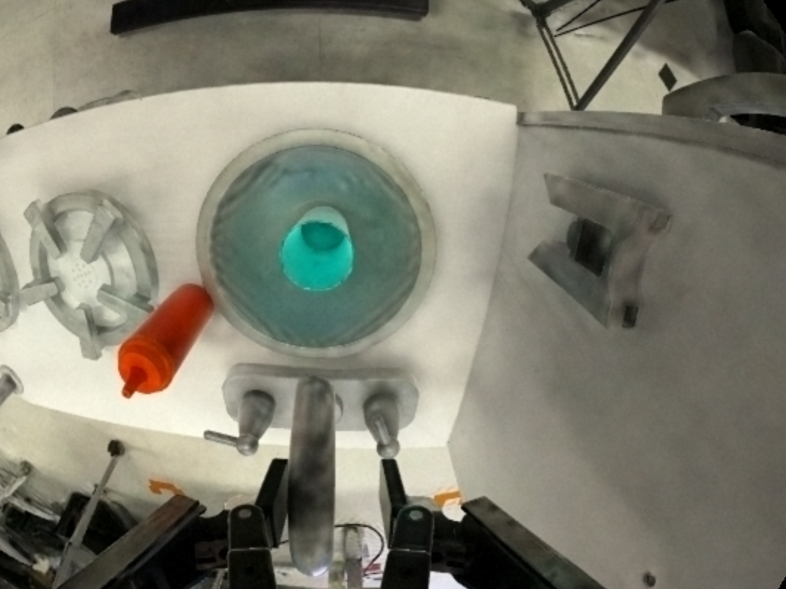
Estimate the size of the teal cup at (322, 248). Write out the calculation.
Physical size: about 5.6 cm
Edges: (291, 280), (347, 224)
Size in the image = sqrt((347 - 291)^2 + (280 - 224)^2) = 79 px
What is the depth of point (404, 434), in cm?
31.4
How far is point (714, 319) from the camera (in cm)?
6.6
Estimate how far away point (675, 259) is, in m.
0.083
